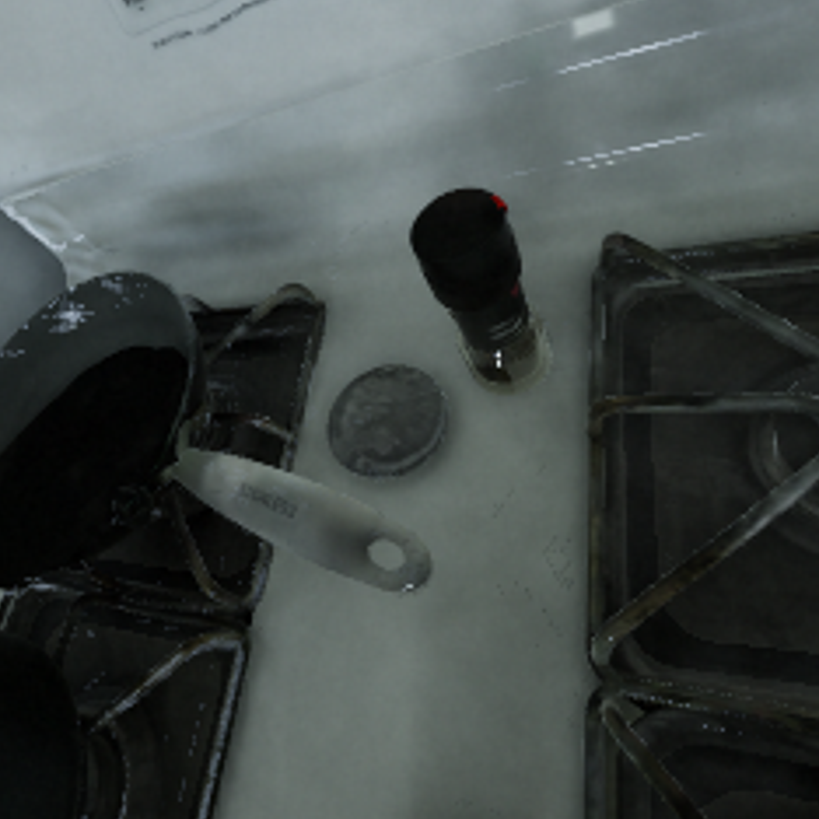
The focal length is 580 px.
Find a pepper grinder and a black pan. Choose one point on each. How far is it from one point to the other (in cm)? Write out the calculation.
Pepper grinder: pixel (502, 344), depth ≈ 28.6 cm
Black pan: pixel (33, 764), depth ≈ 25.9 cm
Difference in the image plane ≈ 28.7 cm
Depth difference = 28.6 - 25.9 = 2.7 cm
Total distance = √(difference in the image plane² + depth difference²) = √(28.7² + 2.7²) = 28.8 cm
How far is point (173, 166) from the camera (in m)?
0.433
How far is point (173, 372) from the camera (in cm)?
37.0
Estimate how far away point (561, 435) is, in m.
0.300
